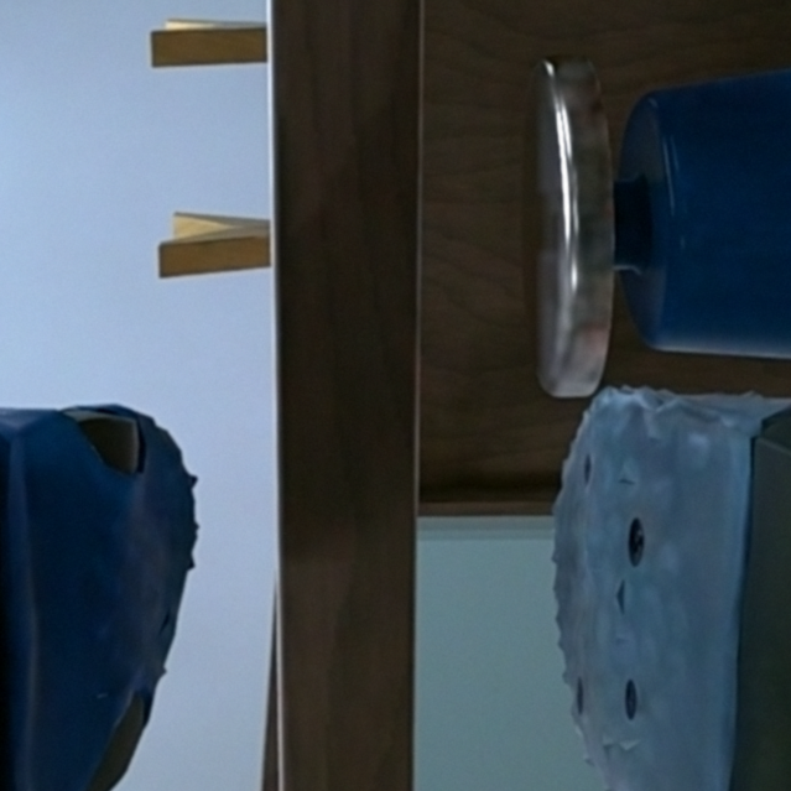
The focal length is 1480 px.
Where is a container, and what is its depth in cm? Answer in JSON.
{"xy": [735, 173], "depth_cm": 18.7}
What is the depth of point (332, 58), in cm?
10.5
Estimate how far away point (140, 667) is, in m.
0.099
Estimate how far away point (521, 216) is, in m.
0.223
